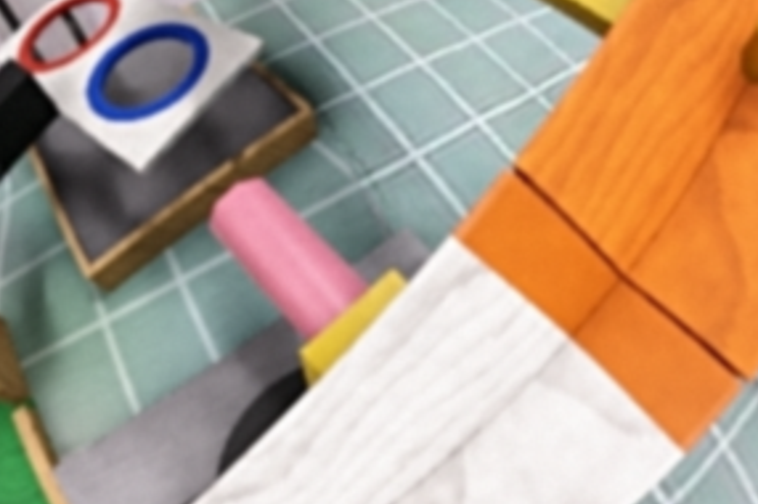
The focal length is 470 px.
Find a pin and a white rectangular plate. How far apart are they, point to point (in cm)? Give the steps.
Pin: pixel (319, 301), depth: about 10.8 cm
White rectangular plate: pixel (155, 128), depth: about 14.7 cm
Gap in the image plane: about 7.2 cm
Depth gap = 14.7 - 10.8 = 3.9 cm
Total distance = sqrt(gap in the image plane^2 + depth gap^2) = sqrt(7.2^2 + 3.9^2) = 8.2 cm
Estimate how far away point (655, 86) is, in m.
0.06
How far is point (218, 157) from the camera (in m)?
0.20
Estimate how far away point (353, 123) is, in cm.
22.2
